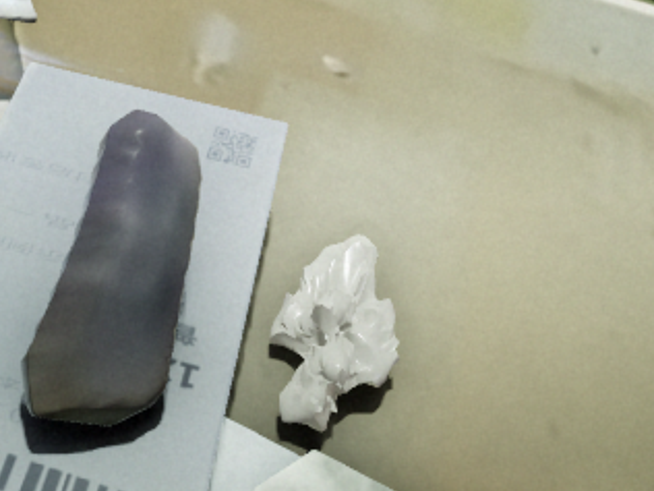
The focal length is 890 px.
How far away does the spot at pixel x=162, y=349 sit from the point where this was shot? (in centimetres)
=> 17.7 cm
checking depth order, the grey-purple elongated block at pixel x=141, y=189 or the crumpled white paper at pixel x=336, y=347 nearer the camera?
=> the grey-purple elongated block
Work out how far the crumpled white paper at pixel x=336, y=347 is from the grey-purple elongated block at pixel x=141, y=189. (in centimetres)
=> 6.4 cm
